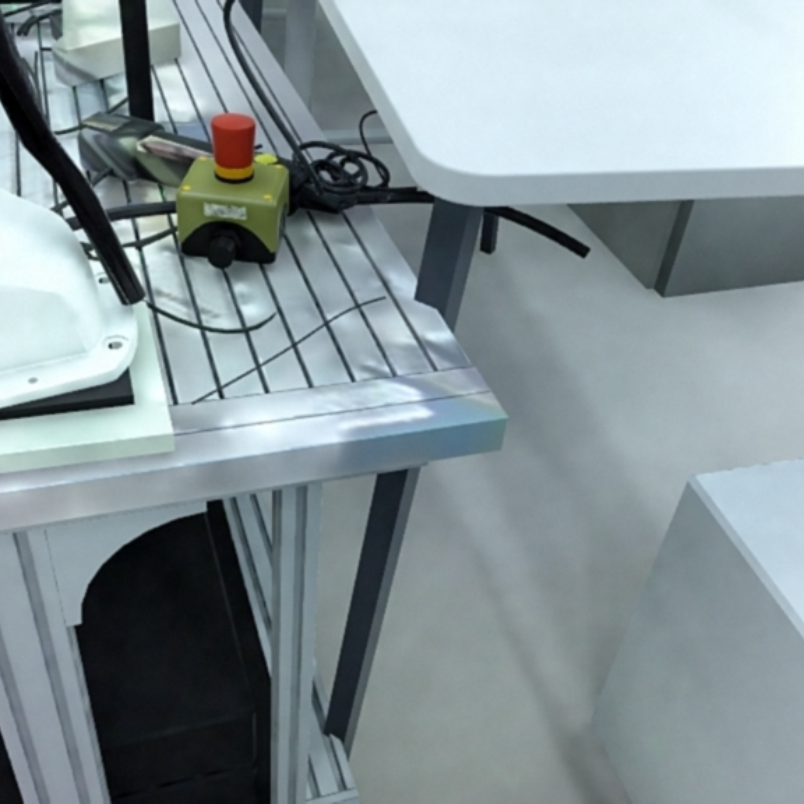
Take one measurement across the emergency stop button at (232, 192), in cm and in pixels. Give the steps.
Real size ~ 11.3 cm
Endpoints: (232, 113), (232, 262)
Size in the image = 262 - 113 = 149 px
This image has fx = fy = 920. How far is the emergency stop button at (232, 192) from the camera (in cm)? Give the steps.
Distance from the camera = focal length * real size / size in the image = 920 * 11.3 / 149 = 69.8 cm
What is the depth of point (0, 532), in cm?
56.7
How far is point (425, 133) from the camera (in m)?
0.586
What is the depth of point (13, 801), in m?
0.850
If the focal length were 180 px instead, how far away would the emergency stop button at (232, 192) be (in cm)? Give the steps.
Distance from the camera = focal length * real size / size in the image = 180 * 11.3 / 149 = 13.7 cm
